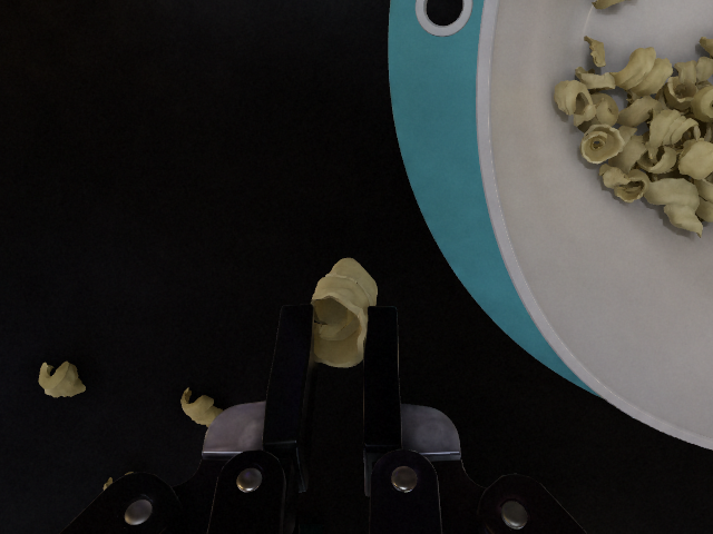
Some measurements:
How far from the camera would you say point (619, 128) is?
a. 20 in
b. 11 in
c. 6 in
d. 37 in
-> b
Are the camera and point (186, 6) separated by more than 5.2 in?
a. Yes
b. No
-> a
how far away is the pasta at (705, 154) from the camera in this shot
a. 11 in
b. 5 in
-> a
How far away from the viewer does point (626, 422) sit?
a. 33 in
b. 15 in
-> b
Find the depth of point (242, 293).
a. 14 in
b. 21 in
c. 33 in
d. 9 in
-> a
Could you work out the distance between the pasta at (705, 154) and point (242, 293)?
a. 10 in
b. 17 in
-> a
